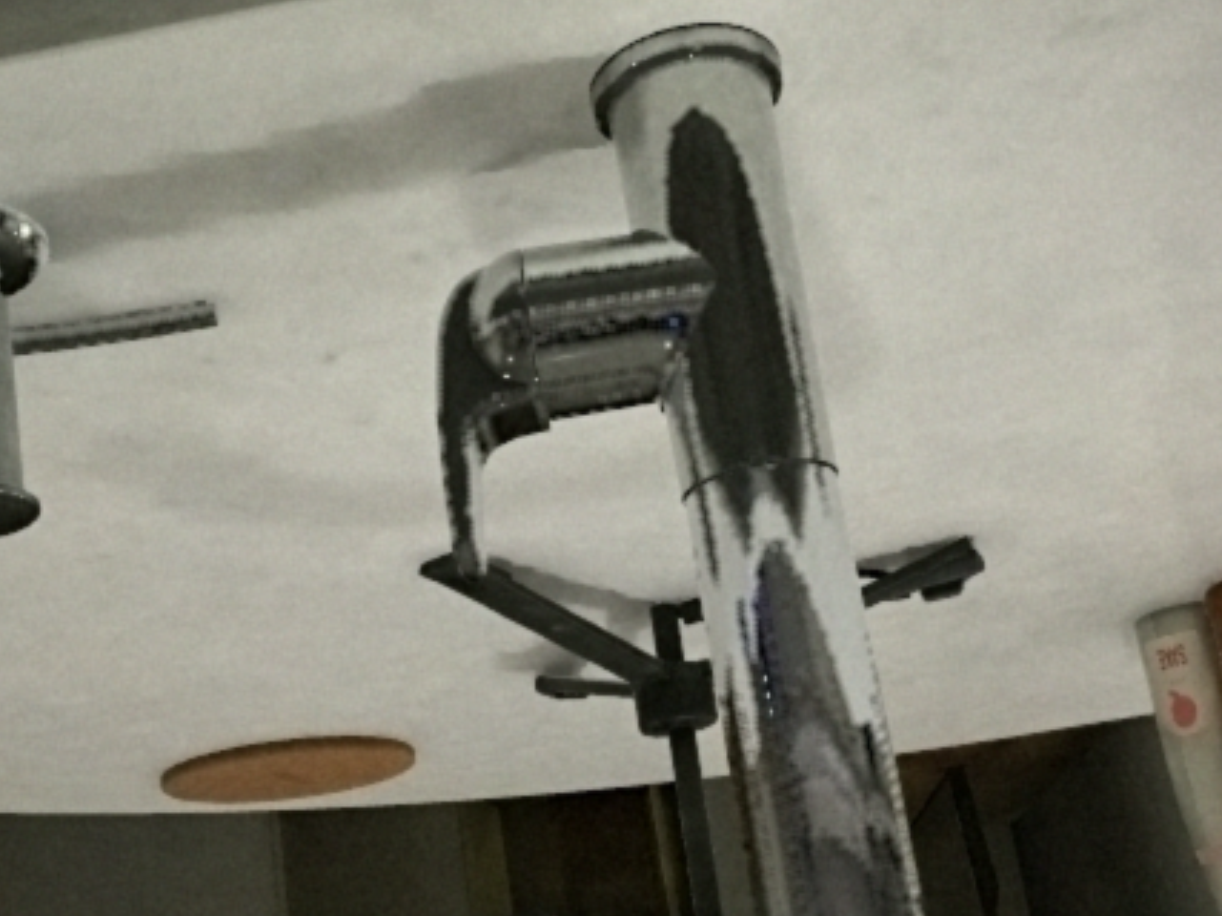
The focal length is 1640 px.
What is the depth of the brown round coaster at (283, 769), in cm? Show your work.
True size ≈ 17.9 cm
Opposite edges: (160, 785), (414, 753)
Size in the image = sqrt((414 - 160)^2 + (785 - 753)^2) = 256 px
Distance from the camera = focal length * true size / size in the image = 1640 * 17.9 / 256 = 114.7 cm
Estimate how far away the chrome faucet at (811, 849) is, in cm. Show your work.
True size ≈ 3.7 cm
Opposite edges: (744, 861), (909, 832)
Size in the image = sqrt((909 - 744)^2 + (861 - 832)^2) = 168 px
Distance from the camera = focal length * true size / size in the image = 1640 * 3.7 / 168 = 36.1 cm
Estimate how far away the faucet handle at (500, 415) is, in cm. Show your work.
True size ≈ 2.7 cm
Opposite edges: (438, 422), (546, 411)
Size in the image = sqrt((546 - 438)^2 + (422 - 411)^2) = 109 px
Distance from the camera = focal length * true size / size in the image = 1640 * 2.7 / 109 = 40.6 cm
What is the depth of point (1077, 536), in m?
0.918
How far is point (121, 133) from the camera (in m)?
0.411
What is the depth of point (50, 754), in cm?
105.1
